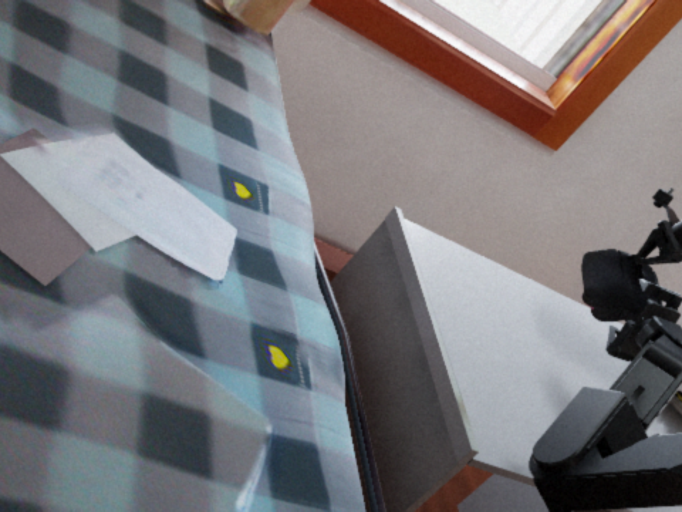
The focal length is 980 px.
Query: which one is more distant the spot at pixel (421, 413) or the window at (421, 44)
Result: the window at (421, 44)
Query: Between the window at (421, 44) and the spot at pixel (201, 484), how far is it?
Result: around 1.7 metres
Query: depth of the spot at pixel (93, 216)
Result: around 1.5 metres
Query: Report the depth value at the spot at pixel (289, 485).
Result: around 1.3 metres
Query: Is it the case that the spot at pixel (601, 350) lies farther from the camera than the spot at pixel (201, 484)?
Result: yes
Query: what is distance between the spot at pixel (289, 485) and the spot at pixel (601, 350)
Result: around 1.0 metres
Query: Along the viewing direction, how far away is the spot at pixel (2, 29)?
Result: around 1.7 metres
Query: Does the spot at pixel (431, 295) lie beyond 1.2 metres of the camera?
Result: yes
